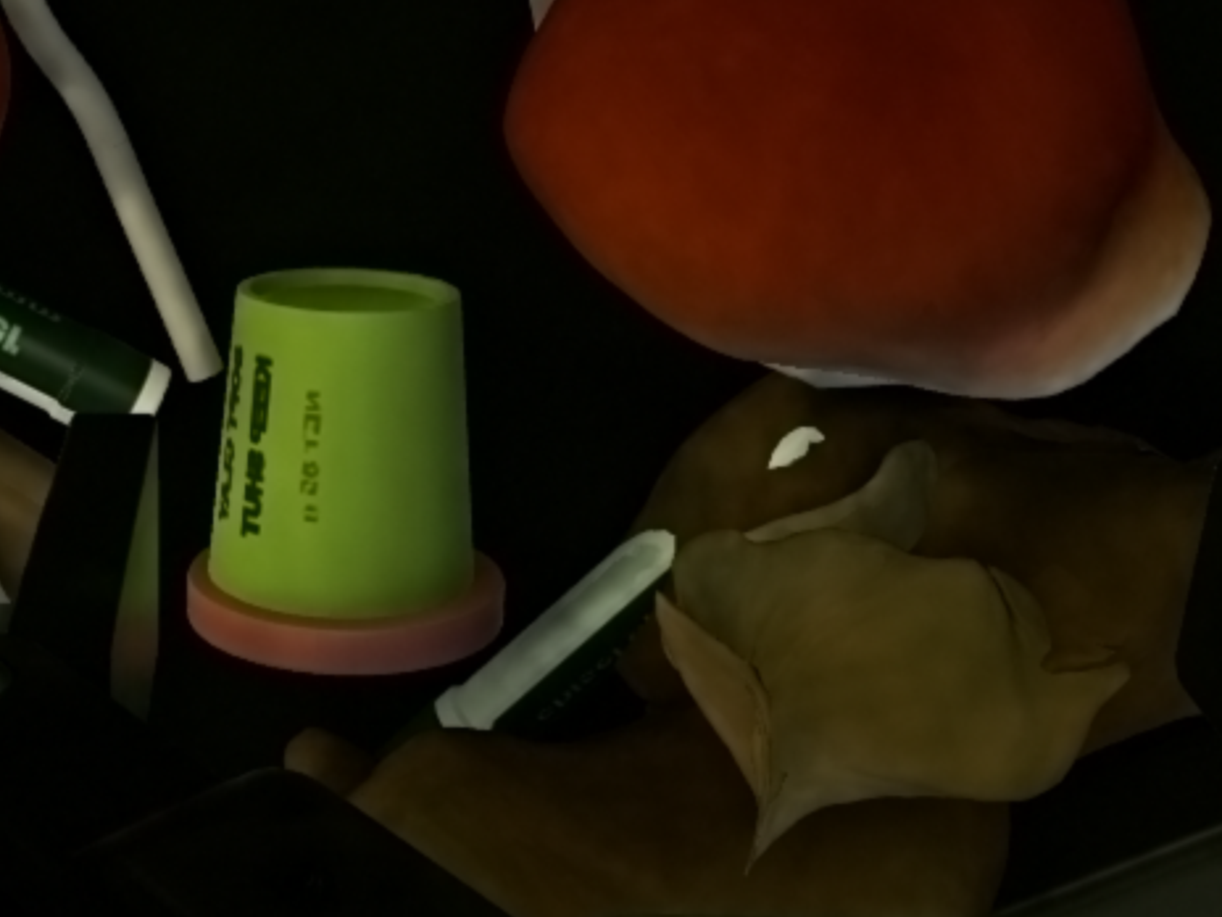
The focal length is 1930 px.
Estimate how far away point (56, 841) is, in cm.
9.6
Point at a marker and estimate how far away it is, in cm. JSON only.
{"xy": [506, 691], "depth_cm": 33.8}
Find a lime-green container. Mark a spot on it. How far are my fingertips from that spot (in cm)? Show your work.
Where the fingertips would meet: at (654, 475), depth ≈ 16.9 cm
Lime-green container: at (304, 380), depth ≈ 29.2 cm
Forward = object depth − fingertip depth = 29.2 − 16.9 = 12.3 cm
Right of the fingertips ≈ -3.4 cm
Down from the fingertips ≈ -0.4 cm
Distance = √(forward² + right² + down²) = √(12.3² + (-3.4)² + (-0.4)²) = 12.8 cm
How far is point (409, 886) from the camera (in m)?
0.087
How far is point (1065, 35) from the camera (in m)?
0.259
